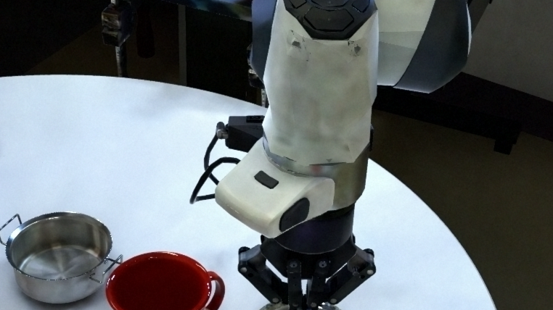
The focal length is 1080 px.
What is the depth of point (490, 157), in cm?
253.7
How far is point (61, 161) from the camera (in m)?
1.200
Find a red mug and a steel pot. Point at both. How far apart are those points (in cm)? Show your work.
Red mug: pixel (173, 305), depth ≈ 100.9 cm
Steel pot: pixel (75, 270), depth ≈ 106.5 cm
Offset in the image plane ≈ 11.1 cm
Depth offset = 106.5 - 100.9 = 5.6 cm
Total distance = √(offset in the image plane² + depth offset²) = √(11.1² + 5.6²) = 12.4 cm
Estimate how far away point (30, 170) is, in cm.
118.3
